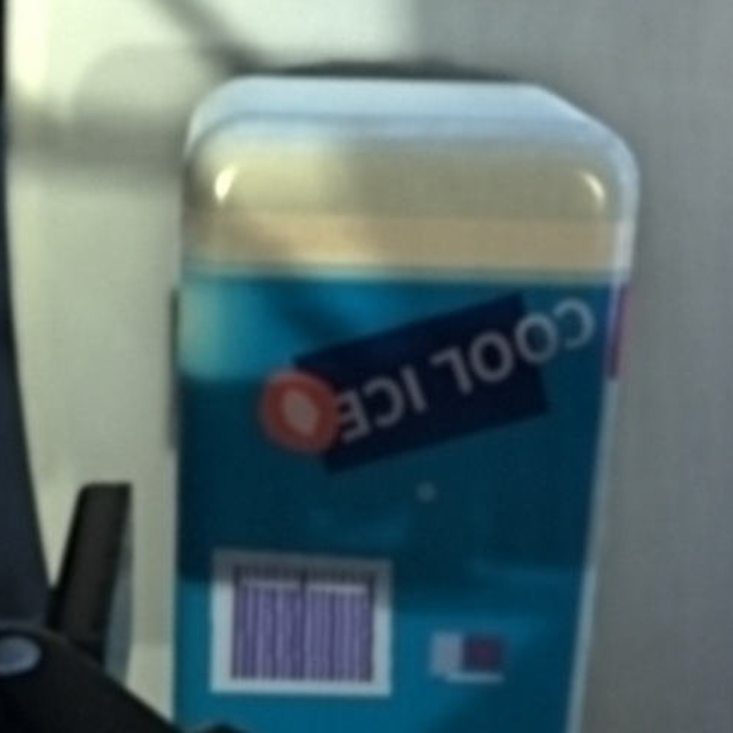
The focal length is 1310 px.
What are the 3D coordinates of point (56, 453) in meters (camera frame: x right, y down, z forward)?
(-0.051, 0.014, 0.212)

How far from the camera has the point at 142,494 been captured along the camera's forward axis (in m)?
0.22

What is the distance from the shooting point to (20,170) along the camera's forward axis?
0.20 meters

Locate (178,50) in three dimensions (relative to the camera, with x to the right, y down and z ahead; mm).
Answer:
(-28, -47, 192)

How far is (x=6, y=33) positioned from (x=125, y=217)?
0.03 metres

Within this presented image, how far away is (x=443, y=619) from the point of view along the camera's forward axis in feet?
0.60

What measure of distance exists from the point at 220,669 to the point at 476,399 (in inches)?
2.01

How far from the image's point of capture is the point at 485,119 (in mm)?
163

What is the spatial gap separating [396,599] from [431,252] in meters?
0.05

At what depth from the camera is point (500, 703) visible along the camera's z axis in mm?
187

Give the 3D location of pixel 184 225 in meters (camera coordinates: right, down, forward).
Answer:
(-0.023, -0.018, 0.163)

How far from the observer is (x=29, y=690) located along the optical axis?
107 mm

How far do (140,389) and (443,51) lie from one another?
0.234 feet

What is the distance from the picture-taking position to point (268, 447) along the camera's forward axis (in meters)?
0.17

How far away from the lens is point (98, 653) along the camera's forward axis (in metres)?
0.12

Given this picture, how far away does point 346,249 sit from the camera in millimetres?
163

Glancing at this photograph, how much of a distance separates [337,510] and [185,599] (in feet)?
0.08

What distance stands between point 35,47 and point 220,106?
0.04 m
